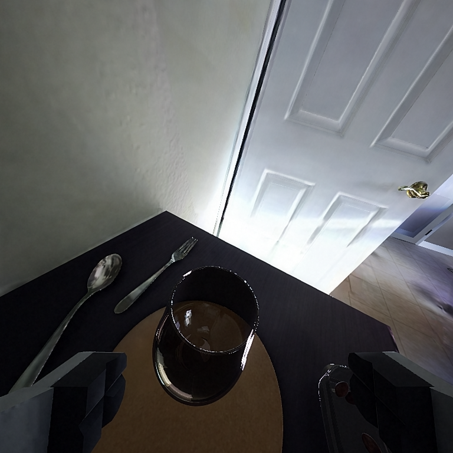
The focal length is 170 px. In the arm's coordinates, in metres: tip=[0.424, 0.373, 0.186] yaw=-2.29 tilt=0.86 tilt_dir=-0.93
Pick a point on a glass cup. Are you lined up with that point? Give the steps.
Glass cup: pixel (222, 334)
Spot straight below the gripper: (188, 426)
Error right in the image ≈ 0.026 m
Error up in the image ≈ 0.071 m
Image right, in the arm's axes = (cos(yaw), sin(yaw)) = (cos(-2.29), sin(-2.29)) = (-0.659, -0.752)
Image up, in the arm's axes = (-sin(yaw), cos(yaw)) = (0.752, -0.659)
Move = error right · image right + error up · image up = 0.026 · (-0.659, -0.752) + 0.071 · (0.752, -0.659) = (0.036, -0.066) m
New position = tip + move = (0.424, 0.373) + (0.036, -0.066) = (0.460, 0.307) m
Length of the move = √(0.036² + (-0.066)²) = 0.075 m
Lined up (within 0.02 m)? 0.075 ≥ 0.02, so no
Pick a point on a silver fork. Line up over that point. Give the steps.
Silver fork: pixel (133, 298)
Spot straight below the gripper: (188, 426)
Error right in the image ≈ -0.093 m
Error up in the image ≈ 0.110 m
Image right, in the arm's axes = (cos(yaw), sin(yaw)) = (cos(-2.29), sin(-2.29)) = (-0.659, -0.752)
Image up, in the arm's axes = (-sin(yaw), cos(yaw)) = (0.752, -0.659)
Move = error right · image right + error up · image up = -0.093 · (-0.659, -0.752) + 0.110 · (0.752, -0.659) = (0.144, -0.003) m
New position = tip + move = (0.424, 0.373) + (0.144, -0.003) = (0.568, 0.370) m
Length of the move = √(0.144² + (-0.003)²) = 0.144 m
Lined up before the move (within 0.02 m)? 0.144 ≥ 0.02, so no
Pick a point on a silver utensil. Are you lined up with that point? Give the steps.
Silver utensil: pixel (99, 276)
Spot straight below the gripper: (188, 426)
Error right in the image ≈ -0.150 m
Error up in the image ≈ 0.137 m
Image right, in the arm's axes = (cos(yaw), sin(yaw)) = (cos(-2.29), sin(-2.29)) = (-0.659, -0.752)
Image up, in the arm's axes = (-sin(yaw), cos(yaw)) = (0.752, -0.659)
Move = error right · image right + error up · image up = -0.150 · (-0.659, -0.752) + 0.137 · (0.752, -0.659) = (0.202, 0.023) m
New position = tip + move = (0.424, 0.373) + (0.202, 0.023) = (0.626, 0.396) m
Length of the move = √(0.202² + 0.023²) = 0.203 m
Lined up (within 0.02 m)? 0.203 ≥ 0.02, so no
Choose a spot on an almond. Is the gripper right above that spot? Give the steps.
Almond: pixel (374, 446)
Spot straight below the gripper: (188, 426)
Error right in the image ≈ 0.184 m
Error up in the image ≈ -0.009 m
Image right, in the arm's axes = (cos(yaw), sin(yaw)) = (cos(-2.29), sin(-2.29)) = (-0.659, -0.752)
Image up, in the arm's axes = (-sin(yaw), cos(yaw)) = (0.752, -0.659)
Move = error right · image right + error up · image up = 0.184 · (-0.659, -0.752) + (-0.009) · (0.752, -0.659) = (-0.128, -0.132) m
New position = tip + move = (0.424, 0.373) + (-0.128, -0.132) = (0.296, 0.241) m
Length of the move = √((-0.128)² + (-0.132)²) = 0.184 m
Lined up (within 0.02 m)? 0.184 ≥ 0.02, so no
